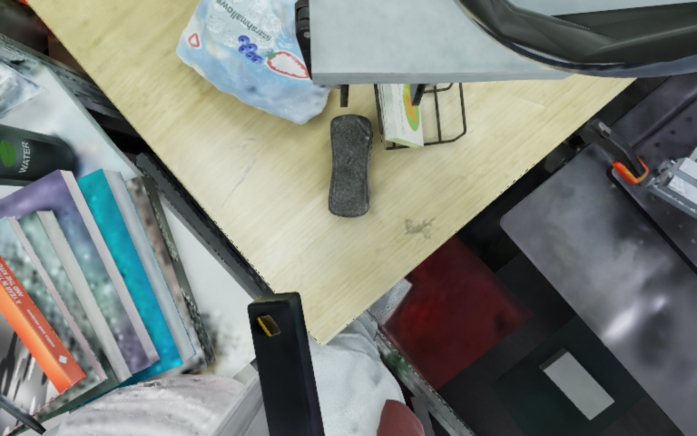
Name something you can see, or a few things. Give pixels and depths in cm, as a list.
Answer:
- stacked book (72, 285): 48.4 cm
- black holder (436, 143): 50.8 cm
- black block (351, 193): 49.2 cm

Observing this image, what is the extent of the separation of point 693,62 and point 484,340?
128.9 cm

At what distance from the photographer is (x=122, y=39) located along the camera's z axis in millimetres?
540

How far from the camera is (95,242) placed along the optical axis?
20.18 inches

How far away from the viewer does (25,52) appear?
0.608 m

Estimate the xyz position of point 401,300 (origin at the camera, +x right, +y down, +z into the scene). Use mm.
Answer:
(169, 262, 1269)

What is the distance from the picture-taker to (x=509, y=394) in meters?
1.250

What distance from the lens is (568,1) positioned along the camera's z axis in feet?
0.255

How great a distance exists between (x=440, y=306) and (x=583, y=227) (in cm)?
75.7

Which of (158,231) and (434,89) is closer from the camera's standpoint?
(434,89)

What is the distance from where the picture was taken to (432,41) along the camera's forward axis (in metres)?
0.185

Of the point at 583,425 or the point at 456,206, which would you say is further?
the point at 583,425

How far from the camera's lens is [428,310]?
1.263 m

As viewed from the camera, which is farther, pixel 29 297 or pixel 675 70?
pixel 29 297

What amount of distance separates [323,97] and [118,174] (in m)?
0.312

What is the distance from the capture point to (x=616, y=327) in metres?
0.550

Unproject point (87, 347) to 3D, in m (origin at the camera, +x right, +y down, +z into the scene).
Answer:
(-0.311, 0.154, 0.474)

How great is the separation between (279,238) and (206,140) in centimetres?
16.5
